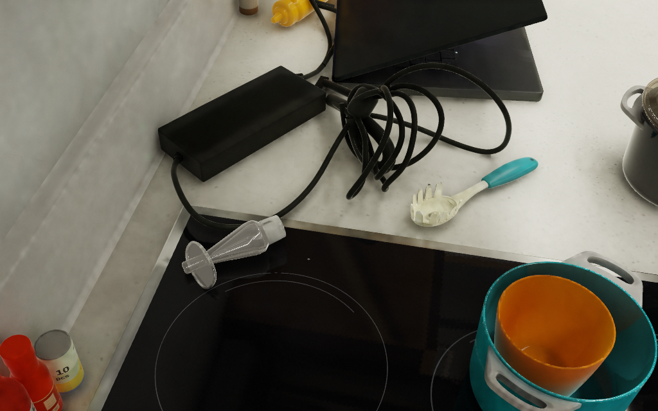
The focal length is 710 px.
lens-to-black power adapter at pixel 222,135 distance - 69.9 cm
distance from pixel 382,381 to pixel 479,173 - 26.8 cm
range the black power adapter at pixel 222,135 to pixel 111,38 - 13.9 cm
pixel 111,38 depth value - 61.8 cm
distance camera to pixel 326,88 - 80.7 cm
